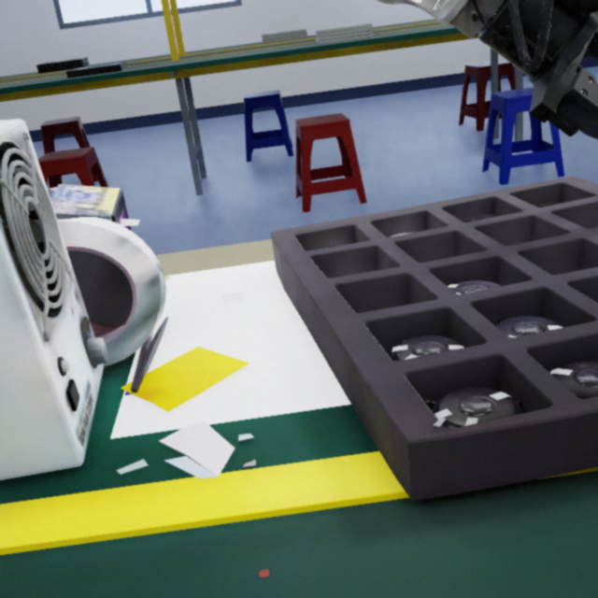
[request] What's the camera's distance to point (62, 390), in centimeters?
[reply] It's 43.2 cm away.
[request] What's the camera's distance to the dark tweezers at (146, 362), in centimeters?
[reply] It's 55.3 cm away.
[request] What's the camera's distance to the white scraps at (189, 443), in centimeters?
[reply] It's 45.0 cm away.
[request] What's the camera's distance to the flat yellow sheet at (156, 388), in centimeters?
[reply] It's 52.1 cm away.
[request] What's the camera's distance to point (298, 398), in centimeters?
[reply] It's 48.7 cm away.
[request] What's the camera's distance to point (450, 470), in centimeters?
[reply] It's 36.9 cm away.
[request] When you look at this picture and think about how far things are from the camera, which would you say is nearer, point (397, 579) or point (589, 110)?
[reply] Point (397, 579) is closer to the camera.
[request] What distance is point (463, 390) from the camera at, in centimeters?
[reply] Somewhere near 42.2 cm.
